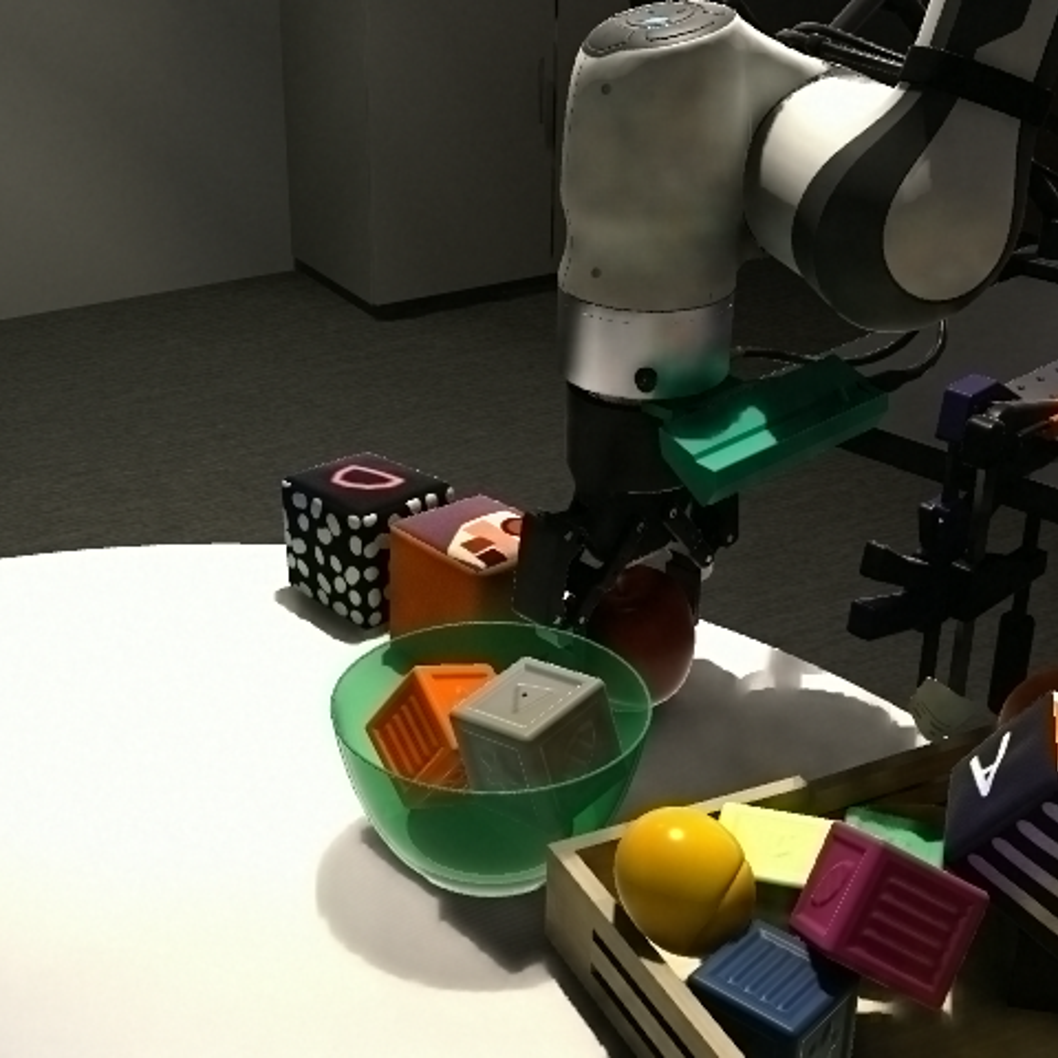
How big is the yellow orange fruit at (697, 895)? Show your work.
Real size ≈ 6.1 cm
Edge pixels: (629, 826), (736, 934)
Apparent size = √((736 − 629)² + (934 − 826)²) = 152 px
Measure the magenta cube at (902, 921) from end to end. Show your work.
Real size ≈ 6.9 cm
Edge pixels: (808, 876), (964, 952)
Apparent size = √((964 − 808)² + (952 − 876)²) = 174 px
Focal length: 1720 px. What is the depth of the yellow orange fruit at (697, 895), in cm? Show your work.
Depth = focal length × real size ÷ apparent size = 1720 × 6.1 ÷ 152 = 69.0 cm
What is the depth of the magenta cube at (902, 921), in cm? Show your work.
Depth = focal length × real size ÷ apparent size = 1720 × 6.9 ÷ 174 = 68.2 cm
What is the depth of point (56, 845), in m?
0.852
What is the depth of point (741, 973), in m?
0.679
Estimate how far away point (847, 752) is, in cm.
91.6
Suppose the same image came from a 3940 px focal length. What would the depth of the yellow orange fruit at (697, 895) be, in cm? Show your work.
Depth = focal length × real size ÷ apparent size = 3940 × 6.1 ÷ 152 = 158.1 cm
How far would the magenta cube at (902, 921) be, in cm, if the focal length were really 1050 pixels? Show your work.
Depth = focal length × real size ÷ apparent size = 1050 × 6.9 ÷ 174 = 41.6 cm
